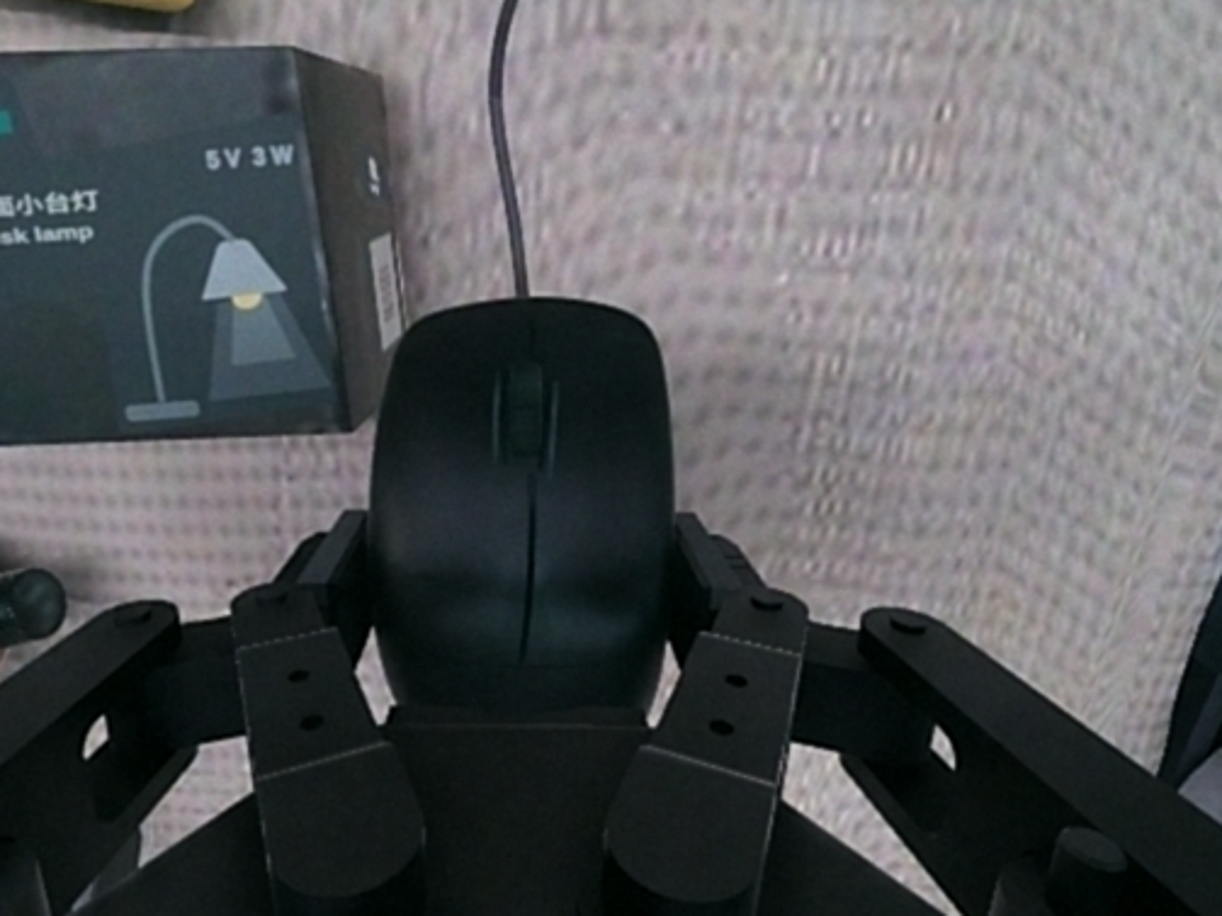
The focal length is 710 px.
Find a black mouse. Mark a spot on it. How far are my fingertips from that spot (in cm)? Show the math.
Where the fingertips would meet: at (519, 557), depth ≈ 15.2 cm
Black mouse: at (550, 440), depth ≈ 12.6 cm
Forward = object depth - fingertip depth = 12.6 - 15.2 = -2.6 cm
Right of the fingertips ≈ 0.5 cm
Down from the fingertips ≈ -2.4 cm
Straight-line distance = √(forward² + right² + down²) = √((-2.6)² + 0.5² + (-2.4)²) = 3.6 cm
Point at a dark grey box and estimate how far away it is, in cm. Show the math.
Location: (239, 171)
Edges: (137, 48), (152, 439)
Size in the image = √((152 - 137)² + (439 - 48)²) = 391 px
Physical size ≈ 10.1 cm
Distance from the camera = focal length · physical size / size in the image = 710 · 10.1 / 391 = 18.3 cm
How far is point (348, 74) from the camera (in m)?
0.208
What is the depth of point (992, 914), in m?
0.070
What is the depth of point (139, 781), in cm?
9.9
